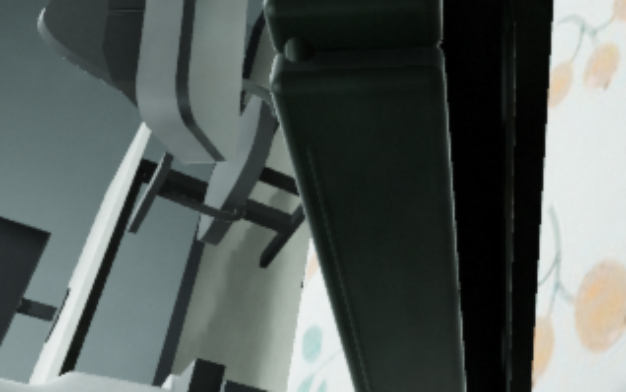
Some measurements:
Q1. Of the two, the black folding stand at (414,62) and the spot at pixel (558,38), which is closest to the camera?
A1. The black folding stand at (414,62)

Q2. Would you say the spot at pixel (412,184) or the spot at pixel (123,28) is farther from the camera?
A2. The spot at pixel (123,28)

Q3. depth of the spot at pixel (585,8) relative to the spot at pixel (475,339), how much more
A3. 9.6 inches

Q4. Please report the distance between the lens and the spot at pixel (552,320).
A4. 9.6 inches

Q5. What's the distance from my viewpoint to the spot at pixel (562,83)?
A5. 11.5 inches

